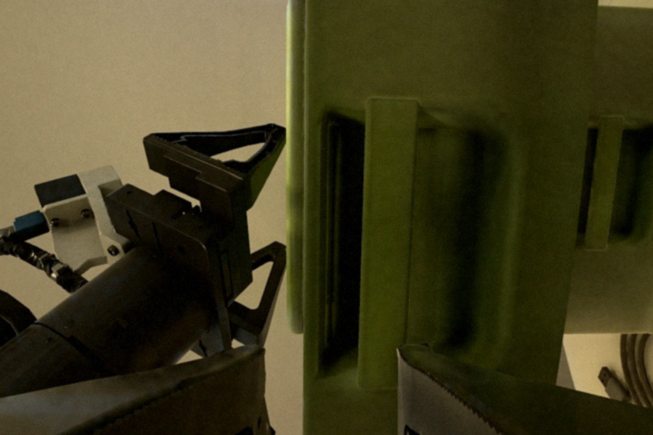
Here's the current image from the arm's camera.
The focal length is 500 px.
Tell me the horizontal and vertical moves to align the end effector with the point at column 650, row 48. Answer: right 13.7 centimeters, up 7.2 centimeters
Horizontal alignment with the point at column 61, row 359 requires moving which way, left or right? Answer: left
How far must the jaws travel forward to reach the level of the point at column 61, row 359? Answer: approx. 10.8 centimeters
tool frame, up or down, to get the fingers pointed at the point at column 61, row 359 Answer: down
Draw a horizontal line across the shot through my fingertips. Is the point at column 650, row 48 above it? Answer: yes
